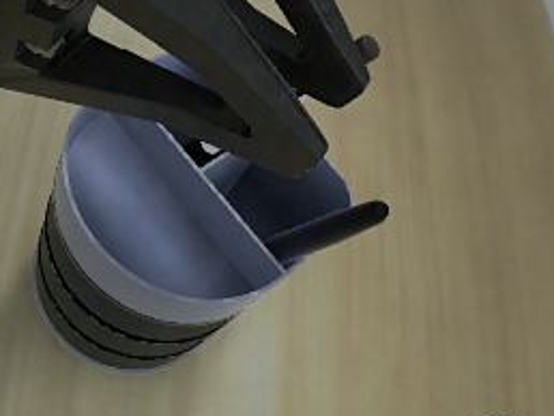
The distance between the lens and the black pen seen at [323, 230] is 167 mm.
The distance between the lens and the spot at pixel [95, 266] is 180 mm.
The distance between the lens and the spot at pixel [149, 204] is 204 mm.
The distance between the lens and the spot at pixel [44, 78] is 141 mm.
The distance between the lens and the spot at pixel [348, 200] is 215 mm.
